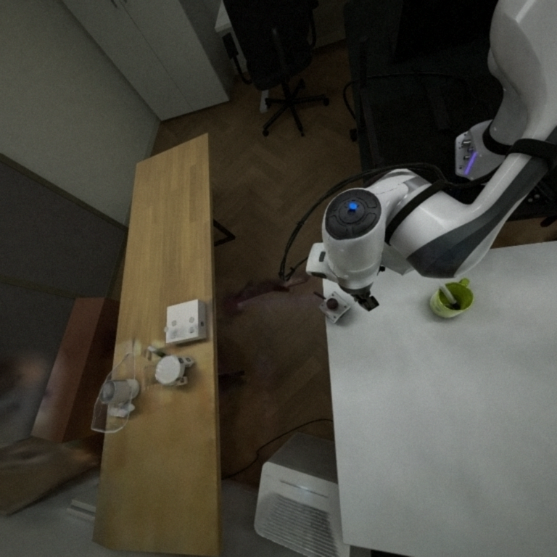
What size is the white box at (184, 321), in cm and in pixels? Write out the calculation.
True size ≈ 16.9 cm
Edges: (166, 325), (205, 318)
Size in the image = sqrt((205 - 166)^2 + (325 - 318)^2) = 40 px
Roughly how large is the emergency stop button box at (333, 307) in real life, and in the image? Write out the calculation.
True size ≈ 8.2 cm
Edges: (326, 316), (343, 298)
Size in the image = sqrt((343 - 326)^2 + (316 - 298)^2) = 25 px
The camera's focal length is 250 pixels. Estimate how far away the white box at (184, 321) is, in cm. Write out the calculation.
Distance = focal length * true size / size in the image = 250 * 16.9 / 40 = 105.6 cm
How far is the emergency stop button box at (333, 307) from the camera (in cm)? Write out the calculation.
Distance = focal length * true size / size in the image = 250 * 8.2 / 25 = 82.0 cm
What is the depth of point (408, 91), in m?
1.01
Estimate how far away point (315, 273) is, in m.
0.46
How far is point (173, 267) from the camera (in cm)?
123.7
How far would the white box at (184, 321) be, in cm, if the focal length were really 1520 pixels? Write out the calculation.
Distance = focal length * true size / size in the image = 1520 * 16.9 / 40 = 642.2 cm
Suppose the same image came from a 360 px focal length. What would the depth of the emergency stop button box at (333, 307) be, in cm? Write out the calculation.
Distance = focal length * true size / size in the image = 360 * 8.2 / 25 = 118.1 cm
